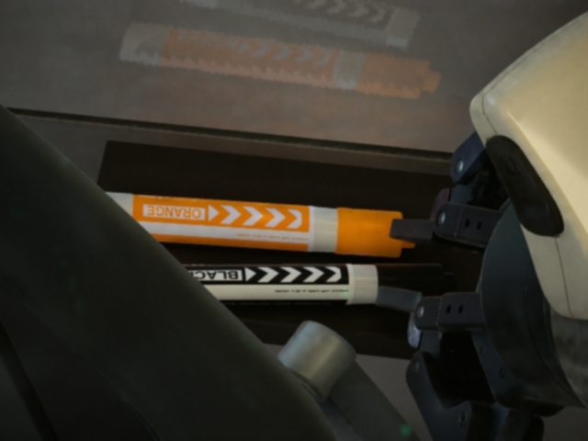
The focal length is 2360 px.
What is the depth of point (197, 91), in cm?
87.3
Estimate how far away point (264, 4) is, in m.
0.805
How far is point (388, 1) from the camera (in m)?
0.791
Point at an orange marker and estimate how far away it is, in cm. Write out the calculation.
Location: (189, 219)
Edge pixels: (219, 245), (222, 200)
Span in pixels = sqrt((222 - 219)**2 + (245 - 200)**2) = 45 px
Physical span ~ 1.7 cm
Distance = focal length * physical span / span in pixels = 2360 * 1.7 / 45 = 89.2 cm
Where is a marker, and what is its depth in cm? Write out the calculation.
Location: (290, 281)
Edge pixels: (280, 264), (280, 304)
Span in pixels = 304 - 264 = 40 px
Physical span ~ 1.5 cm
Distance = focal length * physical span / span in pixels = 2360 * 1.5 / 40 = 88.5 cm
